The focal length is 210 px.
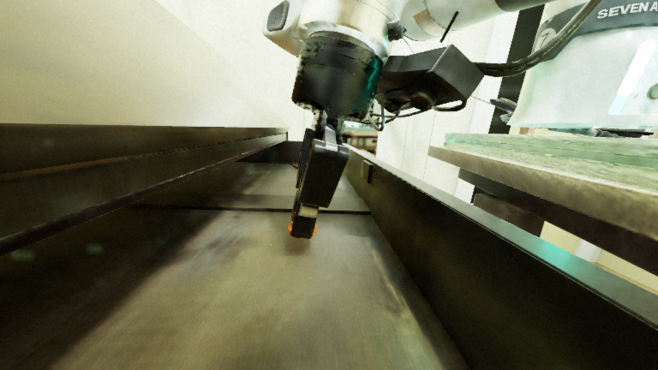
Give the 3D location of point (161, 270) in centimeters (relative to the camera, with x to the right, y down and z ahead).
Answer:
(-15.3, 7.8, 19.6)

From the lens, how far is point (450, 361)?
132 millimetres

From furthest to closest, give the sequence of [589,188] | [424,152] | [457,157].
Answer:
[424,152] > [457,157] > [589,188]

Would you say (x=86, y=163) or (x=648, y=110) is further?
(x=648, y=110)

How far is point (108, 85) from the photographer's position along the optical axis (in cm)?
11.6

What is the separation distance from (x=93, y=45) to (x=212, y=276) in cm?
18.2

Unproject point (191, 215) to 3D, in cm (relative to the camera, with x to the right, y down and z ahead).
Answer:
(-20.0, 4.4, 31.2)

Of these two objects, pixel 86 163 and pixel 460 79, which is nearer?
pixel 86 163

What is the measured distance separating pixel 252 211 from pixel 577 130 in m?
0.596

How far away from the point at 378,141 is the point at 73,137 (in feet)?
4.073

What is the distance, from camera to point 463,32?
3.624 ft

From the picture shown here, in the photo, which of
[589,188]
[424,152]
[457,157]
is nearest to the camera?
[589,188]

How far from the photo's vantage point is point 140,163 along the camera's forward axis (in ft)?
0.435

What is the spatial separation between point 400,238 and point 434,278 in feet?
0.224

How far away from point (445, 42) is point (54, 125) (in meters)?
1.447

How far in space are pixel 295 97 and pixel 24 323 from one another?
0.241 m

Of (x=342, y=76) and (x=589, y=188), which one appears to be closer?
(x=342, y=76)

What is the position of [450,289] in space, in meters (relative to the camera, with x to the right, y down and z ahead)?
(0.085, 0.073, 0.150)

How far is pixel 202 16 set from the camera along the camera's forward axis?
1.075 metres

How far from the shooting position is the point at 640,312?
0.216 feet

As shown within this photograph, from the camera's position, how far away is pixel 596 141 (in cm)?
20.3

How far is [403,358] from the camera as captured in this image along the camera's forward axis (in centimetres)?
13.2

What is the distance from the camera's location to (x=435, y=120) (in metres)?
1.230
